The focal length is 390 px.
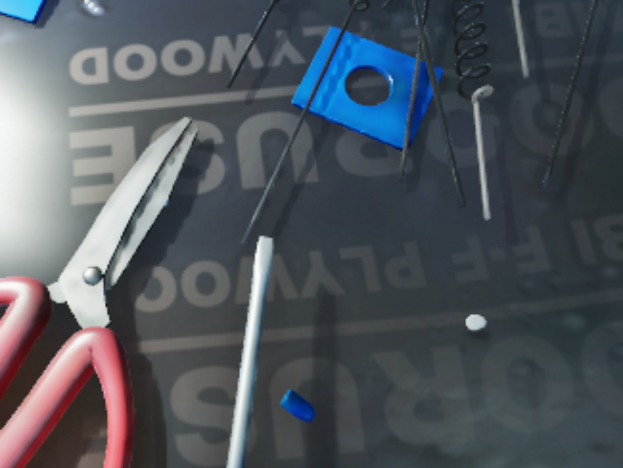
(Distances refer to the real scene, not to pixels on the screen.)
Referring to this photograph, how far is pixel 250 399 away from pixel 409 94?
4.40 inches

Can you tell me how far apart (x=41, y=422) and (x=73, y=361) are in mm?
18

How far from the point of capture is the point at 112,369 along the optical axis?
0.091m

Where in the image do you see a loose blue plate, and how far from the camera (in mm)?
(395, 64), 149 mm

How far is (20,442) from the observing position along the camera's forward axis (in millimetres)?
79

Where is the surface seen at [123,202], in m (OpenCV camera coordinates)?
(-0.059, -0.008, 0.110)

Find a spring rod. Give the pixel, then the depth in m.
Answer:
(449,144), 0.099 m

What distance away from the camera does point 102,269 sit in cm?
10.1

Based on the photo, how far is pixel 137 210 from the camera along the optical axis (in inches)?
4.38

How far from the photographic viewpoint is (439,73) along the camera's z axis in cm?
15.1

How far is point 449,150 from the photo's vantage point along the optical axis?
0.321 feet

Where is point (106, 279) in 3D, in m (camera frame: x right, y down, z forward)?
(-0.062, 0.015, 0.102)

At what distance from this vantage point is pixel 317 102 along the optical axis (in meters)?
0.139

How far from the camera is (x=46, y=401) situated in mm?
84
